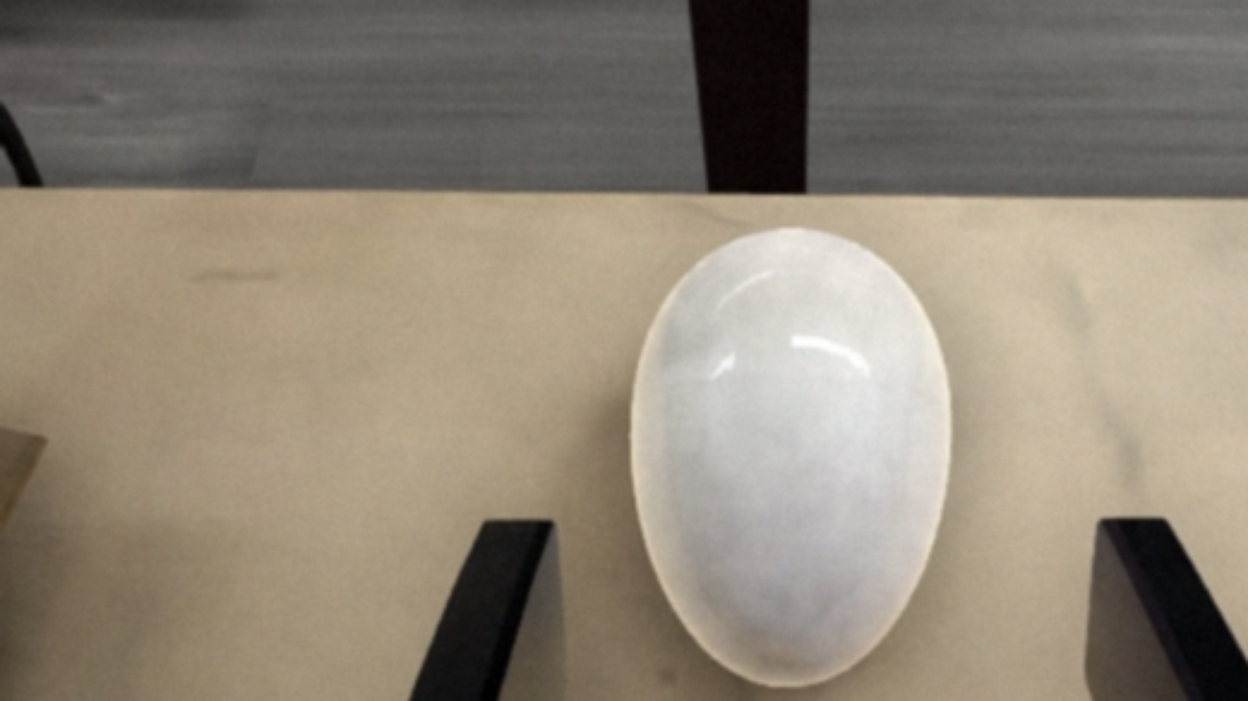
Question: For a two-finger grasp, how wide is the egg @ [795, 469]? Tell me briefly.
Answer: I'd estimate 42 millimetres.

Question: distance camera the egg @ [795, 469]
Tell me briefly.
Answer: Approximately 135 millimetres.

